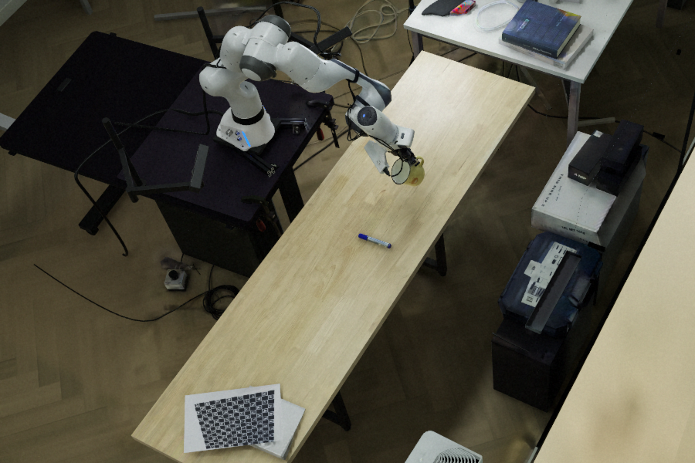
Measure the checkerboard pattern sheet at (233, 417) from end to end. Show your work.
Physical size ≈ 30.9 cm
Endpoints: (184, 424), (281, 412)
Size in the image = √((281 - 184)² + (424 - 412)²) = 98 px
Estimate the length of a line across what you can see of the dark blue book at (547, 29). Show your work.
Physical size ≈ 24.8 cm
Endpoints: (512, 18), (571, 38)
Size in the image = √((571 - 512)² + (38 - 18)²) = 62 px
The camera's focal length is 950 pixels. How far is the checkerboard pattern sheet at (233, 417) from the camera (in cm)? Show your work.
Depth = focal length × physical size / size in the image = 950 × 30.9 / 98 = 299.5 cm
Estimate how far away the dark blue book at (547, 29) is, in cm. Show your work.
Depth = focal length × physical size / size in the image = 950 × 24.8 / 62 = 380.0 cm
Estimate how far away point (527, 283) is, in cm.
347.1
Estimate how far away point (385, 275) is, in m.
3.299
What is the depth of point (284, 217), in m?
4.361
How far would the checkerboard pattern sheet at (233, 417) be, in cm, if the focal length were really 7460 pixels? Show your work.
Depth = focal length × physical size / size in the image = 7460 × 30.9 / 98 = 2352.2 cm
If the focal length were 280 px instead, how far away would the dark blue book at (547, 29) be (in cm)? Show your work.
Depth = focal length × physical size / size in the image = 280 × 24.8 / 62 = 112.0 cm
